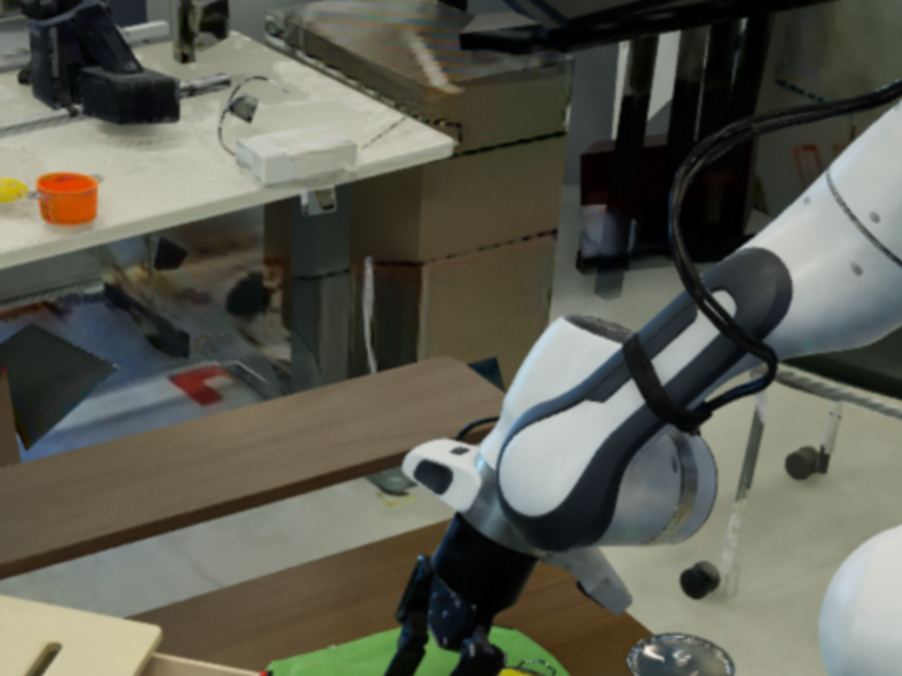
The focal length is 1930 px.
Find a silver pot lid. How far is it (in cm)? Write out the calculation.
Pixel: (664, 668)
Edges: (629, 654), (735, 675)
Apparent span = sqrt((735 - 629)^2 + (675 - 654)^2) = 108 px
Physical span ≈ 9.7 cm
Distance = focal length * physical span / apparent span = 1930 * 9.7 / 108 = 173.3 cm
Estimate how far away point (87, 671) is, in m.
1.504
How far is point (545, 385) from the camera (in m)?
1.403
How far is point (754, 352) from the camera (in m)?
1.217
